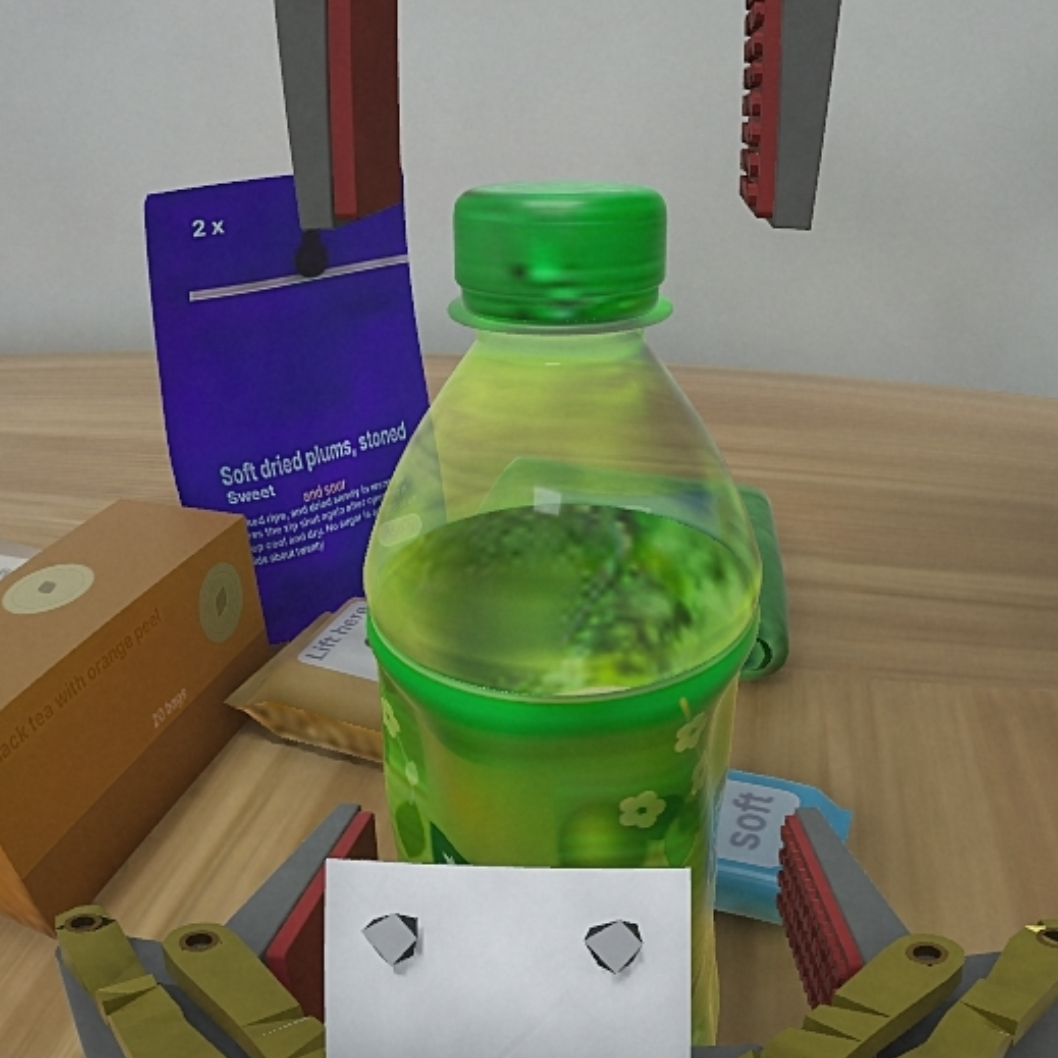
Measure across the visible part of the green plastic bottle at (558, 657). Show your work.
Actual span ≈ 5.6 cm
Opposite edges: (367, 637), (739, 676)
Apparent span = √((739 - 367)² + (676 - 637)²) = 374 px
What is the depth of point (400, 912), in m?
0.063
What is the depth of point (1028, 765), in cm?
31.2
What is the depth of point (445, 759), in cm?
13.5
